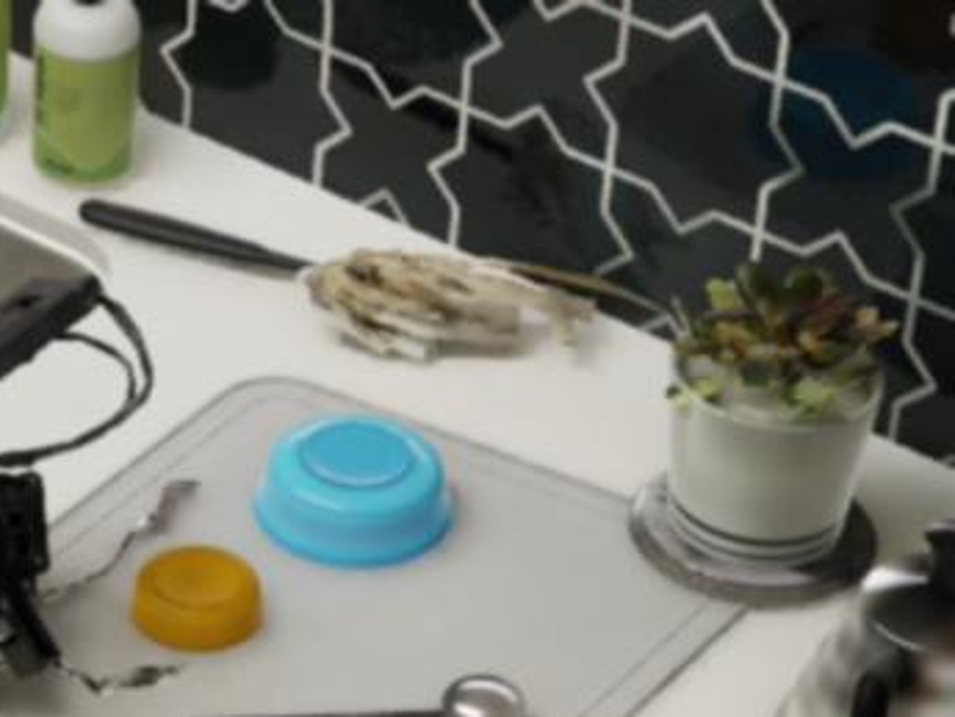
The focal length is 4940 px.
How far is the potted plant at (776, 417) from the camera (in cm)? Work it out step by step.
Actual size ≈ 17.1 cm
Edge pixels: (764, 566), (789, 271)
Size in the image = √((789 - 764)² + (566 - 271)²) = 296 px
Depth = focal length · actual size / size in the image = 4940 · 17.1 / 296 = 285.4 cm
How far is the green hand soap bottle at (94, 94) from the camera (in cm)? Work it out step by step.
Actual size ≈ 6.7 cm
Edge pixels: (33, 93), (137, 96)
Size in the image = √((137 - 33)² + (96 - 93)²) = 104 px
Depth = focal length · actual size / size in the image = 4940 · 6.7 / 104 = 318.2 cm
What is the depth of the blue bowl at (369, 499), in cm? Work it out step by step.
Actual size ≈ 11.5 cm
Edge pixels: (265, 469), (453, 516)
Size in the image = √((453 - 265)² + (516 - 469)²) = 194 px
Depth = focal length · actual size / size in the image = 4940 · 11.5 / 194 = 292.8 cm
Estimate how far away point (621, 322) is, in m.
3.077
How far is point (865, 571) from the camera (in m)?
2.875
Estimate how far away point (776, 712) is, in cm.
276.8
